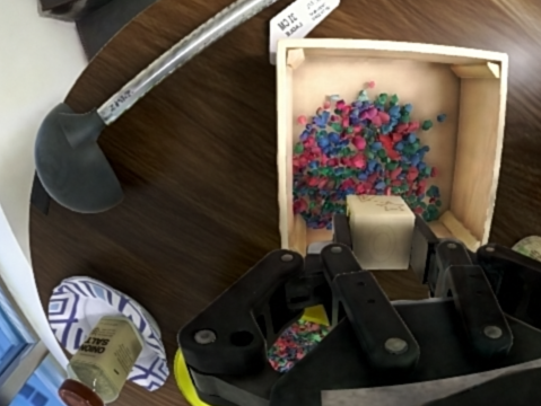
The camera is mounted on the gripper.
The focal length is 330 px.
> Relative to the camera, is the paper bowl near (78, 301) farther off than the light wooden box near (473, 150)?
Yep.
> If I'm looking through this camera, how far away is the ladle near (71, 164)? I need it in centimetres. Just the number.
18.6
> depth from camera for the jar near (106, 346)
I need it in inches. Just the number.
10.6
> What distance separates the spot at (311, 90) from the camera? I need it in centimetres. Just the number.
21.5
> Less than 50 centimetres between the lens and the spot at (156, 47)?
Yep.
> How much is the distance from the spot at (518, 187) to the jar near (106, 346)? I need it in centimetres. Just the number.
39.3
